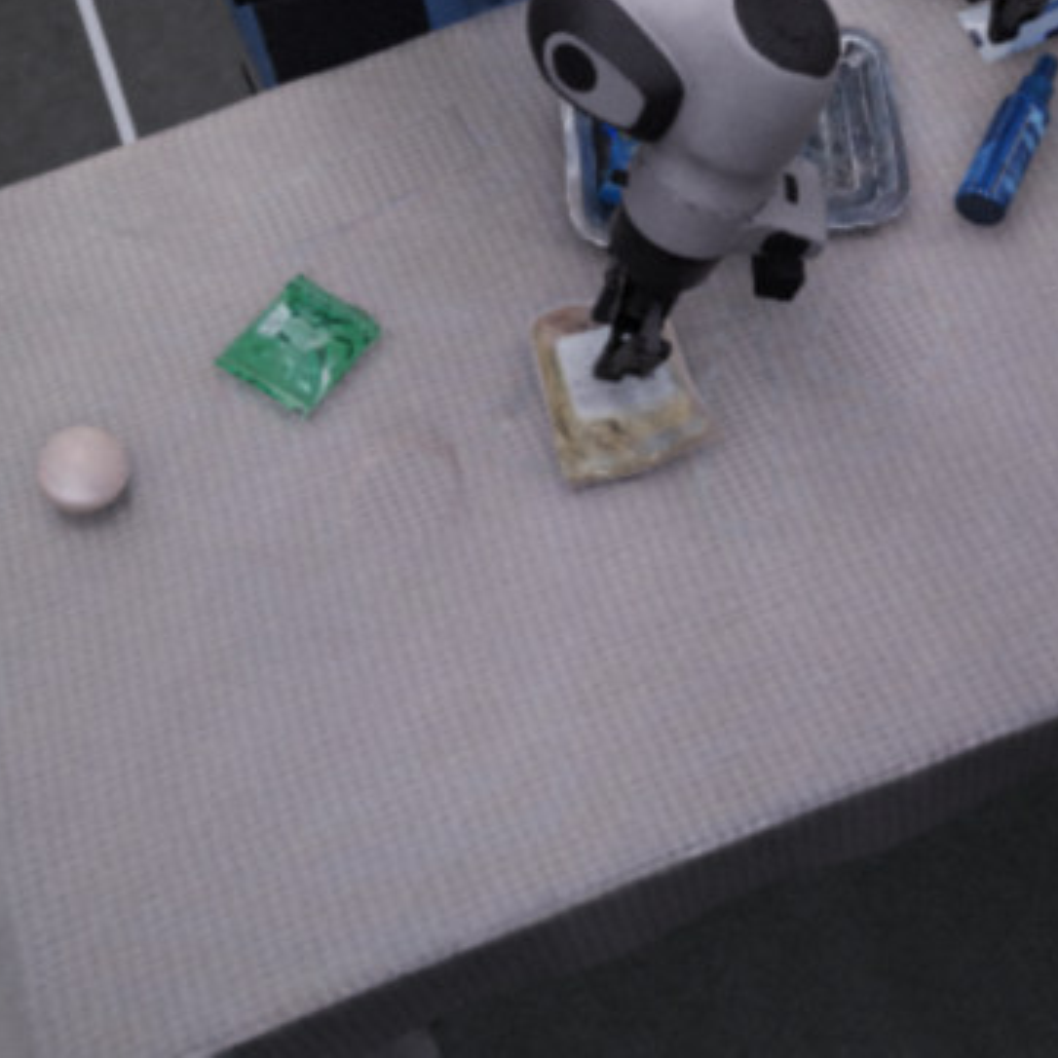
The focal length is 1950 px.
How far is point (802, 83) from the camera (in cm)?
107.8
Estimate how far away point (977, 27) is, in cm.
154.5
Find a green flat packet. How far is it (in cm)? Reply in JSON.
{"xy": [293, 346], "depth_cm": 145.2}
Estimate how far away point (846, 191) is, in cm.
148.4
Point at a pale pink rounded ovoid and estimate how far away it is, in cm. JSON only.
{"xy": [74, 460], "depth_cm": 137.4}
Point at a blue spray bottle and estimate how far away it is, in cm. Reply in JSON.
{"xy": [974, 197], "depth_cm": 143.3}
